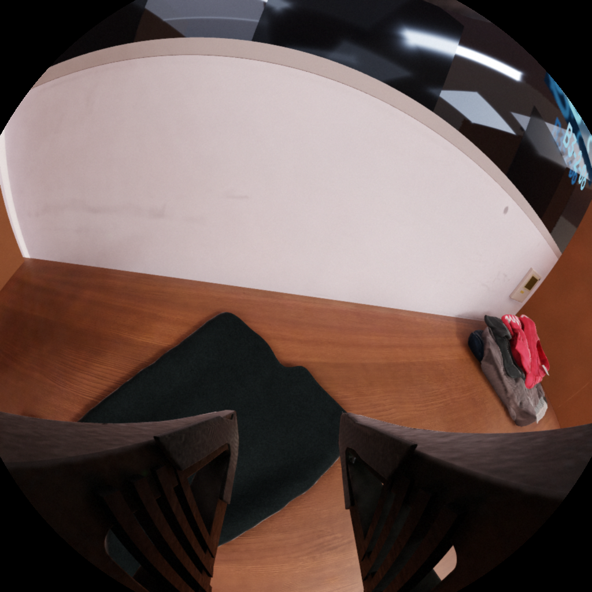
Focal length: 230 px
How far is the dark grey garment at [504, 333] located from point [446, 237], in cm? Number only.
31.0

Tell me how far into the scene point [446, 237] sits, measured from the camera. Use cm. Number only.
38.0

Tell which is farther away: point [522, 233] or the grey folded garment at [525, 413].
point [522, 233]

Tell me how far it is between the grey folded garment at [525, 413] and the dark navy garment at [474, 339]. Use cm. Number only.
24.8

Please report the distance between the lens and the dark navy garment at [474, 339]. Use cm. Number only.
46.1

